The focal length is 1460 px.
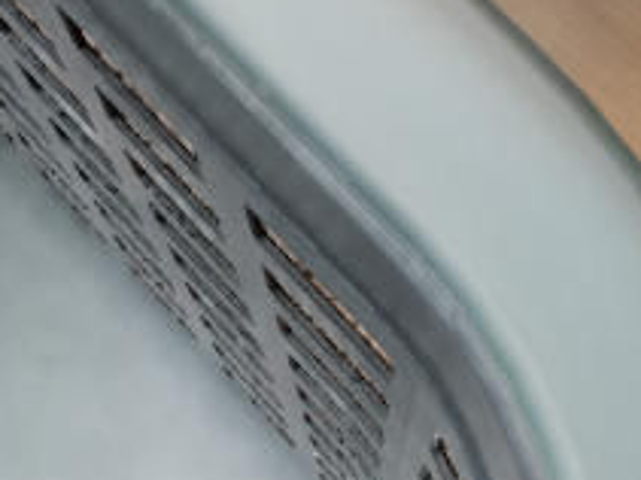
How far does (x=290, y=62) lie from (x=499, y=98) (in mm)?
19

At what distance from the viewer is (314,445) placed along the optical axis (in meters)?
0.312

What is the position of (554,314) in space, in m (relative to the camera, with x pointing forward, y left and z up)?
(0.126, -0.020, -0.006)

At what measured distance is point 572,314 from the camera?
0.413 ft

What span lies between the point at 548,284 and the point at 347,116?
0.024 meters

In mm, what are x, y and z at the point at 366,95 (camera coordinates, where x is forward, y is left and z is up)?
(133, -4, 13)

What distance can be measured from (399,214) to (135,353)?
0.883 feet

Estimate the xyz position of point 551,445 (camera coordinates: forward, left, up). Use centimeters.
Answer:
(12.4, -2.0, -1.8)

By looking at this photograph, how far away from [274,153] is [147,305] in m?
0.247

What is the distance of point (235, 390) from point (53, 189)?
7.0cm

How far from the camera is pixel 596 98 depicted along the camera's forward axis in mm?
424

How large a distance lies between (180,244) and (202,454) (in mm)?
138

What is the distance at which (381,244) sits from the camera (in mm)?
138

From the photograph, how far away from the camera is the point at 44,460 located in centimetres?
38.7

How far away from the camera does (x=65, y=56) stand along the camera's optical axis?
20.6 centimetres

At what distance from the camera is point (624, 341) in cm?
12.5

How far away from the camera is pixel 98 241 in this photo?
0.388 meters

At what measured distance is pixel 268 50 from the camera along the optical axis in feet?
0.444
